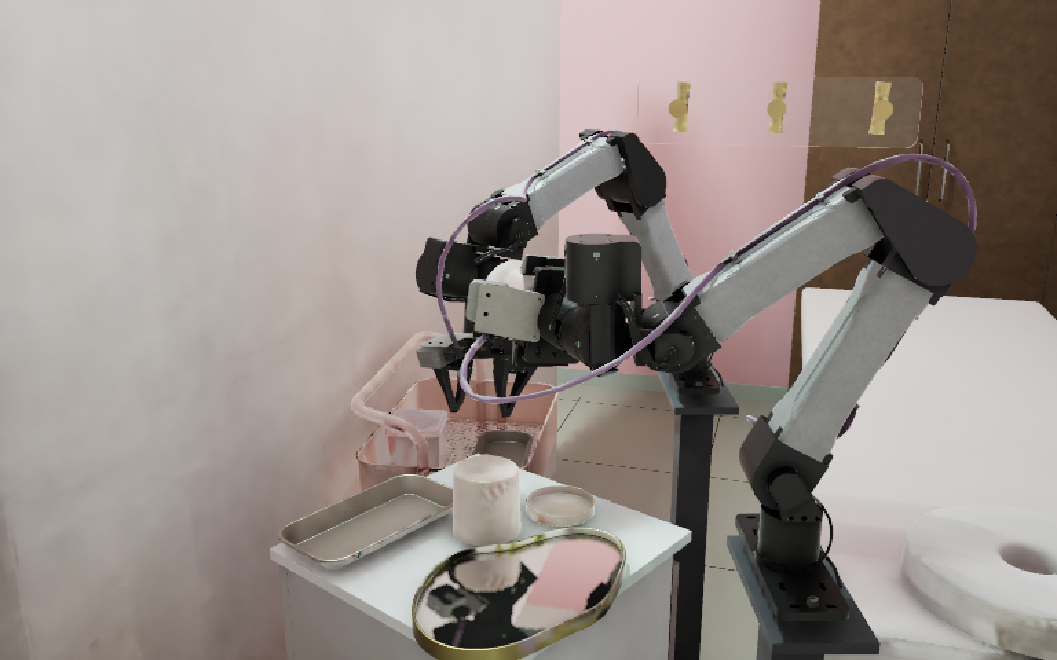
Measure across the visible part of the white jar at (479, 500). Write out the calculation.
Real size ~ 8.0 cm
Edge pixels: (453, 500), (519, 500)
Size in pixels = 519 - 453 = 66 px
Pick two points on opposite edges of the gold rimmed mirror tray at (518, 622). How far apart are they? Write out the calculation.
Real size ~ 23.3 cm
Edge pixels: (411, 621), (624, 575)
Size in pixels = sqrt((624 - 411)**2 + (621 - 575)**2) = 218 px
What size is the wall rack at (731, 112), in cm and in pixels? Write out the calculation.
Real size ~ 18.1 cm
Edge pixels: (637, 112), (920, 112)
Size in pixels = 920 - 637 = 283 px
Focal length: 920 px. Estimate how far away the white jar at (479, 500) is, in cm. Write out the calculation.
Distance from the camera = focal length * real size / size in pixels = 920 * 8.0 / 66 = 111.5 cm
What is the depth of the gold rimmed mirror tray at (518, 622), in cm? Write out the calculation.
Distance from the camera = focal length * real size / size in pixels = 920 * 23.3 / 218 = 98.3 cm
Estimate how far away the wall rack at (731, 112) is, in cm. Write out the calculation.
Distance from the camera = focal length * real size / size in pixels = 920 * 18.1 / 283 = 58.8 cm
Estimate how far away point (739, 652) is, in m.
2.29
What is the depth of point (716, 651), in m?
2.30
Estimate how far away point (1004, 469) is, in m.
1.57
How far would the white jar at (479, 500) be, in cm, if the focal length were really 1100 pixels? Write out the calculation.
Distance from the camera = focal length * real size / size in pixels = 1100 * 8.0 / 66 = 133.3 cm
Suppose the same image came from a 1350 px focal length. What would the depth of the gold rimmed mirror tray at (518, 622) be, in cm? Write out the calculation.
Distance from the camera = focal length * real size / size in pixels = 1350 * 23.3 / 218 = 144.3 cm
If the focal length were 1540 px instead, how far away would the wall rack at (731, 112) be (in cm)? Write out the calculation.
Distance from the camera = focal length * real size / size in pixels = 1540 * 18.1 / 283 = 98.5 cm
